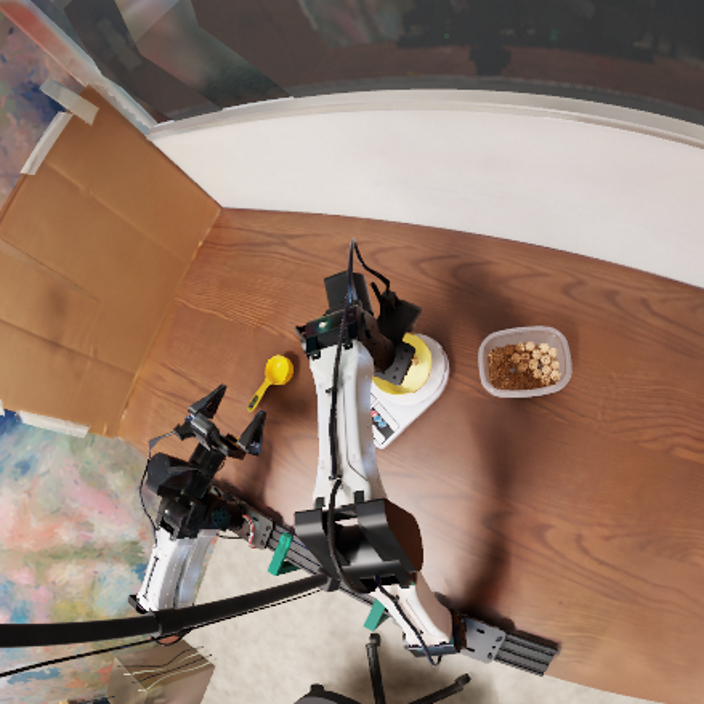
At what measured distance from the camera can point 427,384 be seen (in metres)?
0.76

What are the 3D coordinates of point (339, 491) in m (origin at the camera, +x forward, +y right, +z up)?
(0.364, -0.012, -0.128)

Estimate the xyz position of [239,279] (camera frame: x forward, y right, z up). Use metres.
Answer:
(1.091, -0.309, 0.198)

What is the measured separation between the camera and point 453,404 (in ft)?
2.51

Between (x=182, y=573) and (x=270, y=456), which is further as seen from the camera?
(x=270, y=456)

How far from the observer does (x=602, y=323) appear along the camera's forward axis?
27.39 inches

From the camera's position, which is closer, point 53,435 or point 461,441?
point 461,441

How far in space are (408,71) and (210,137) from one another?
1.750 feet

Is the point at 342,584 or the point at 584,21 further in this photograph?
the point at 342,584

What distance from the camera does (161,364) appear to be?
3.644 feet

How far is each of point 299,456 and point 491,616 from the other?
50.7 centimetres

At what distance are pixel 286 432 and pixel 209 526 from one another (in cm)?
26.9

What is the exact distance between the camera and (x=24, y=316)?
789mm

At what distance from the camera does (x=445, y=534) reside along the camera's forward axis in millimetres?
688

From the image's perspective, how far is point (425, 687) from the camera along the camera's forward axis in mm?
1157

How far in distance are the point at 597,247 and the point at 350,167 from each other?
0.54m

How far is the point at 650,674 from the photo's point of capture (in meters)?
0.44
